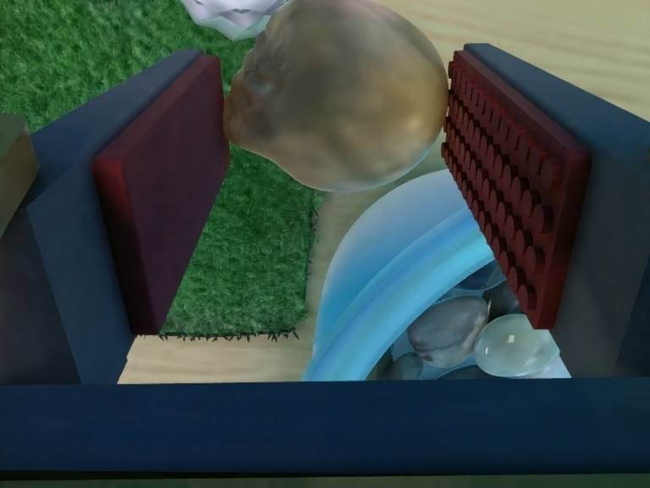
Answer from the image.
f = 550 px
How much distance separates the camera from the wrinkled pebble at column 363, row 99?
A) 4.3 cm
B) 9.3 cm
B)
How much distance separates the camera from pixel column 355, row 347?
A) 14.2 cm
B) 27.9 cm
A)
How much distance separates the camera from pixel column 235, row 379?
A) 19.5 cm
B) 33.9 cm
B)
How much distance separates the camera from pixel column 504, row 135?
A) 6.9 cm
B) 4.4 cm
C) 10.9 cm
A)
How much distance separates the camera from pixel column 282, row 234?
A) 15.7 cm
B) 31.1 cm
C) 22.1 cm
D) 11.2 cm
B)
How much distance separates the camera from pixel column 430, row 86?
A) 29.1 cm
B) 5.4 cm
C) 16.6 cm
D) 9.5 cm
D)
